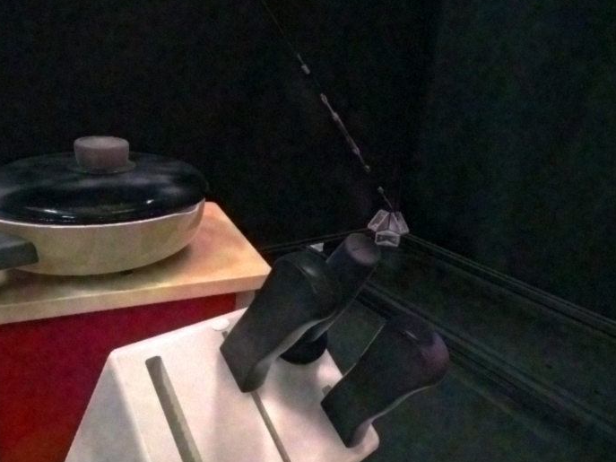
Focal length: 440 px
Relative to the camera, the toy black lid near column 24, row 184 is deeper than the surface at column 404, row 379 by 110 mm.
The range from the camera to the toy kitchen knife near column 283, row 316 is 125 mm.
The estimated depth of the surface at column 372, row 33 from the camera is 545 mm.
